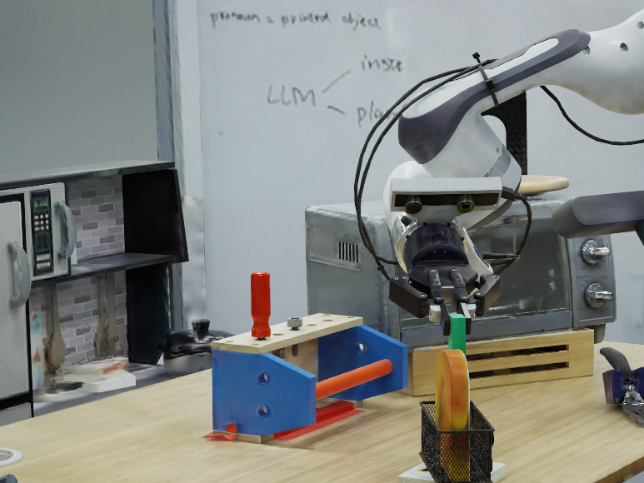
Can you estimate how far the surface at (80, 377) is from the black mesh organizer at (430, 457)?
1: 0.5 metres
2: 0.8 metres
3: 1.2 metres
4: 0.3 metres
3
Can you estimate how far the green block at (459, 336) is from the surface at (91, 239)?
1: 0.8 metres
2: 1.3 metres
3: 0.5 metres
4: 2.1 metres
2
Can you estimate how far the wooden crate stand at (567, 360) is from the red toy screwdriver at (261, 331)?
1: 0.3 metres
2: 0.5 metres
2
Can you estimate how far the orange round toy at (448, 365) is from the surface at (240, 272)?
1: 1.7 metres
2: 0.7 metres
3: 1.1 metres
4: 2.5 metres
1
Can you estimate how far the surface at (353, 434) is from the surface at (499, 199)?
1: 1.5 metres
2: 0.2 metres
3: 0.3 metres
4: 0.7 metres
3
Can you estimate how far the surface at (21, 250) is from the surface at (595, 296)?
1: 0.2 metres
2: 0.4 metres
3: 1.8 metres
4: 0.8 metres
4
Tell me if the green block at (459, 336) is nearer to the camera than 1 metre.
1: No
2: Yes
1
